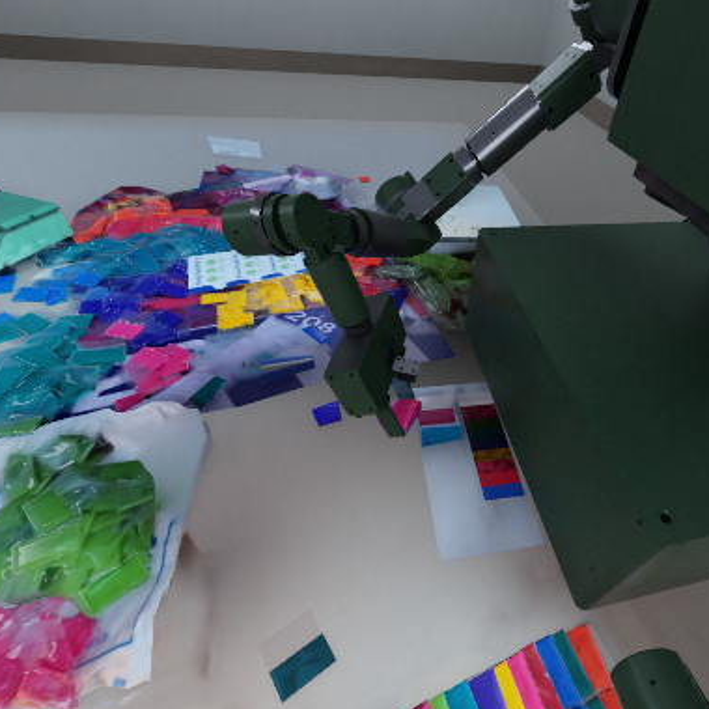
How far into the scene is the white sack at [127, 627], counting from the camera?
468 mm
How far into the scene is the pale grey sheet at [459, 474], counting from the camera?
569 mm
How far into the scene is the spot at [478, 487], counting from the camera?
548 mm
How far into the scene is the green packet at [96, 599], counting from the camera?
510 mm
How far into the scene is the spot at [540, 708], counting from the camera?
330 mm
